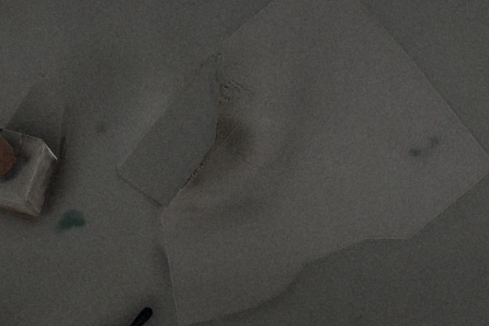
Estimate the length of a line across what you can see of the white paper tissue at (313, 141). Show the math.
Real size ≈ 14.3 cm
Endpoints: (169, 261), (412, 60)
Size in pixels = √((412 - 169)² + (261 - 60)²) = 315 px
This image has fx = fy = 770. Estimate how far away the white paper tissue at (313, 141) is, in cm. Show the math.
Distance = focal length × real size / size in pixels = 770 × 14.3 / 315 = 35.0 cm
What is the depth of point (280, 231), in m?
0.338
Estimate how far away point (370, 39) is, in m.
0.352
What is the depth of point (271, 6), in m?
0.351
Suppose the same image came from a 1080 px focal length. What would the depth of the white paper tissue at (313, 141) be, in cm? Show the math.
Distance = focal length × real size / size in pixels = 1080 × 14.3 / 315 = 49.0 cm
